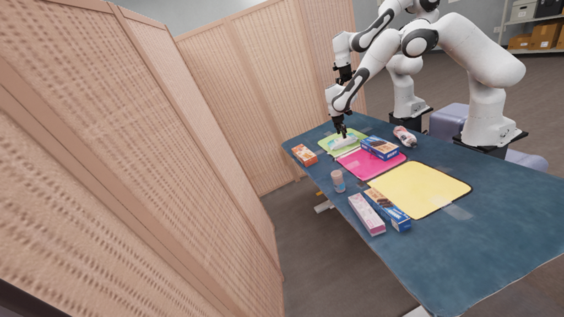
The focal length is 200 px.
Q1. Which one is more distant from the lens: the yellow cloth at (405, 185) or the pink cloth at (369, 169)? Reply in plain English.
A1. The pink cloth is the farther one.

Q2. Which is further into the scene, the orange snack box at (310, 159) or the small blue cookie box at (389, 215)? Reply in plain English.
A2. The orange snack box, by depth.

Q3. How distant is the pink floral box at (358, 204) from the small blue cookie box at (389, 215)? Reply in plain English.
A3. Approximately 13.0 centimetres.

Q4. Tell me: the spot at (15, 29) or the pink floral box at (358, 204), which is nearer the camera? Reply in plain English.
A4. The spot at (15, 29), by the look of it.

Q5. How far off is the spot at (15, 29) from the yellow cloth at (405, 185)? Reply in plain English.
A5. ~122.5 centimetres

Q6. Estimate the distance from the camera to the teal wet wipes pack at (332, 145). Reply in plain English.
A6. The camera is 133.7 centimetres from the teal wet wipes pack at (332, 145).

